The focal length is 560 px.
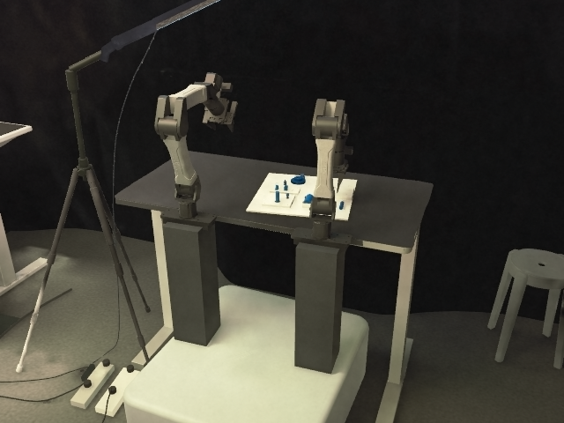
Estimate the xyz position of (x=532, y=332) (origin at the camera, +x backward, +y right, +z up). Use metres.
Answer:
(-2.780, 1.251, -0.605)

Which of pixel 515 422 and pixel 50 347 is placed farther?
pixel 50 347

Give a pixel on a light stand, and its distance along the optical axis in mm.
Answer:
(196, 4), 1956 mm

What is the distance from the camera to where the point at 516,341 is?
271.9 centimetres

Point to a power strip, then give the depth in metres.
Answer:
[102, 375], 2.459 metres

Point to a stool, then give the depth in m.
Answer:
[532,271], 2.422 m

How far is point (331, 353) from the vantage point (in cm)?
199.7

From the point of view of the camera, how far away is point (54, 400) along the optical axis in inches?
93.32

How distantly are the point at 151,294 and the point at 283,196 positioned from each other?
1262 millimetres

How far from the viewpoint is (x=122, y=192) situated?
226.3 centimetres

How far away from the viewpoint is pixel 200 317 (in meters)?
2.123

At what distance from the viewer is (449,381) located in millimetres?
2473

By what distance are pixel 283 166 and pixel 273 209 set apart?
0.470m

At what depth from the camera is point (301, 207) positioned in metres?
2.119

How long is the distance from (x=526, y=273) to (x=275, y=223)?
1.173 metres

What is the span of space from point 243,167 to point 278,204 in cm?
44.9

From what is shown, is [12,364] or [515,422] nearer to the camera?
[515,422]

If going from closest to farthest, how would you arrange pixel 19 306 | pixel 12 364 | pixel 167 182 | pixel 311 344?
pixel 311 344 < pixel 167 182 < pixel 12 364 < pixel 19 306

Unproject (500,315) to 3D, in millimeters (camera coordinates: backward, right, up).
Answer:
(-2912, 1140, -541)

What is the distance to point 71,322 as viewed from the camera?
2.853m
